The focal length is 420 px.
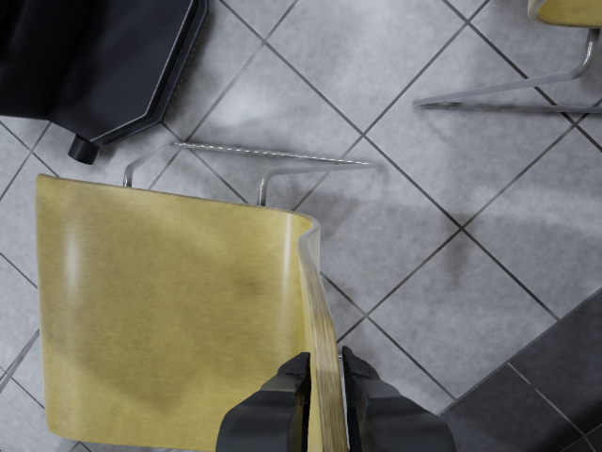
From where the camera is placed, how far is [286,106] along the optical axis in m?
0.93

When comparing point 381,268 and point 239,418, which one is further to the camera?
point 381,268

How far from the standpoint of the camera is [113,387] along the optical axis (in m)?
0.61

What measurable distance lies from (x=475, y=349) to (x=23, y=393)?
1.28 m

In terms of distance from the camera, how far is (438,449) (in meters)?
0.11

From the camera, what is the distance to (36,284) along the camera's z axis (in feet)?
3.77

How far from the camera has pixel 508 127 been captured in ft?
2.83

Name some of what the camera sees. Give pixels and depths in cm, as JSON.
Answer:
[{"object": "wooden chair", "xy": [159, 269], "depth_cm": 56.4}]

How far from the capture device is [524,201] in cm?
88.4

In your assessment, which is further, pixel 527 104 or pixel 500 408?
pixel 500 408

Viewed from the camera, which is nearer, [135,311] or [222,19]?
[135,311]

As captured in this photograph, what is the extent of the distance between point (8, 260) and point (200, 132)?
67.6 cm

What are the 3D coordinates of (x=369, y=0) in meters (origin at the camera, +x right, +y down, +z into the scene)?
(0.141, -0.467, 0.861)

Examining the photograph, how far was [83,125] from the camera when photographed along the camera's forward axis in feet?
3.10

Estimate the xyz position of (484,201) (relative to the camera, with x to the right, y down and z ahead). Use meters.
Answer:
(0.397, -0.054, 0.898)

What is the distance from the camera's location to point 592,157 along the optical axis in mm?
845

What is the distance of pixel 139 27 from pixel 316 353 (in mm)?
934

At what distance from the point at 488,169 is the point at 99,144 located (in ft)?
2.92
